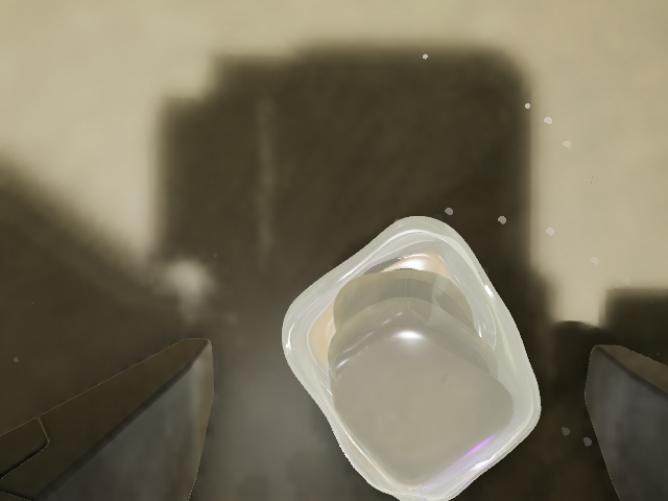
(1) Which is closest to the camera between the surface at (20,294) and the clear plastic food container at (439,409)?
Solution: the clear plastic food container at (439,409)
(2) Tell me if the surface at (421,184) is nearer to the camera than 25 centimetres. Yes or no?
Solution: yes
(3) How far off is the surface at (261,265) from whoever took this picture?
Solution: 12.7 centimetres
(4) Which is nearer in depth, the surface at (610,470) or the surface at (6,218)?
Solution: the surface at (610,470)
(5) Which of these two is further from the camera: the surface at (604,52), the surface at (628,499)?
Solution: the surface at (604,52)
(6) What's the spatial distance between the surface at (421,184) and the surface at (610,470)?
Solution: 6.0 centimetres
